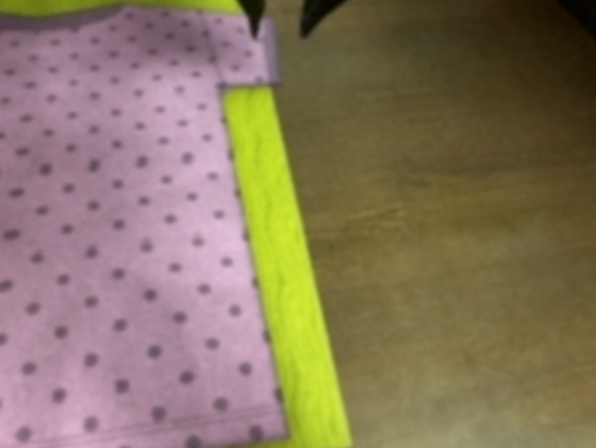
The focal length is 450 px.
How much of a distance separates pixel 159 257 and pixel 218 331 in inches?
2.61

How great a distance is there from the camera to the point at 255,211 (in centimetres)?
34.3

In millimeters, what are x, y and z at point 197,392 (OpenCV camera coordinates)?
(-62, 100, 262)

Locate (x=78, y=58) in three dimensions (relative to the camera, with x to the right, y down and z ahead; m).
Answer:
(-0.205, -0.152, 0.386)

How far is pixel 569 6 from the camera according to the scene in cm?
74.1

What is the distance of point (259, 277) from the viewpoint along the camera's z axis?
315 mm

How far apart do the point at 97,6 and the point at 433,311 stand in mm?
442

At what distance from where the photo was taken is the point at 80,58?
0.386m

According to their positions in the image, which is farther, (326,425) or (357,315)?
(357,315)

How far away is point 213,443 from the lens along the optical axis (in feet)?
0.820

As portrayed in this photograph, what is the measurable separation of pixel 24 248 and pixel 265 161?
7.61 inches

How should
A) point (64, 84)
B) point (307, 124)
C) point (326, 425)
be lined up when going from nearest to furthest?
point (326, 425)
point (64, 84)
point (307, 124)

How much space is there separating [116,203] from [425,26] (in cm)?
52.9

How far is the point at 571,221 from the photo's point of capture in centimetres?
51.5

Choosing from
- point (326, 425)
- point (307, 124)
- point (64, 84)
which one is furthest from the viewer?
point (307, 124)

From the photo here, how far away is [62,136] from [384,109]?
366 millimetres

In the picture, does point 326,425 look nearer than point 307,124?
Yes

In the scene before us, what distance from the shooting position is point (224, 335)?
28.3cm

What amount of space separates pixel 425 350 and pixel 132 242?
0.259m

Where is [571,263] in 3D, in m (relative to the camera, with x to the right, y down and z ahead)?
(0.256, 0.038, 0.485)

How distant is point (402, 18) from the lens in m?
0.663

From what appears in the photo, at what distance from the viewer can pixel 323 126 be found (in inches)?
20.49
